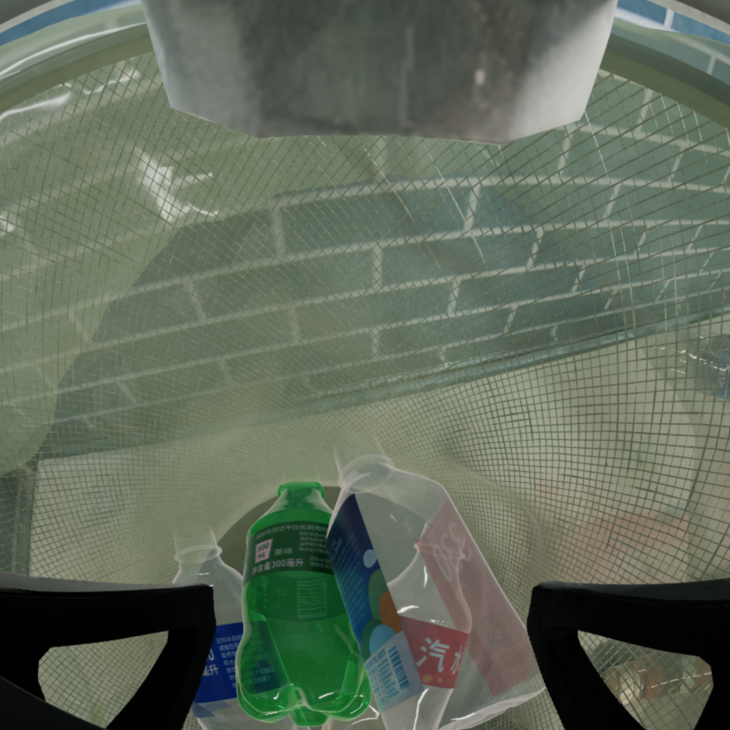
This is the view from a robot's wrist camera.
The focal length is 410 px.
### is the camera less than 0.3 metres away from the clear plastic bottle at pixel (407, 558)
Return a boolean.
True

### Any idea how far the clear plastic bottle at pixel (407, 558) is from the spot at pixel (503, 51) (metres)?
0.157 metres

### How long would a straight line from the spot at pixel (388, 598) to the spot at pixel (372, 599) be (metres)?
0.010 metres

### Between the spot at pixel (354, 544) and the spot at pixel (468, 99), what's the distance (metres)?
0.164 metres

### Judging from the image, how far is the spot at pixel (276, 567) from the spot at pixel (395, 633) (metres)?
0.077 metres

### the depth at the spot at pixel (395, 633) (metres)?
0.123 metres

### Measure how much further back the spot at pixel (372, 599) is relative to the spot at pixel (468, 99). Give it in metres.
0.119 metres

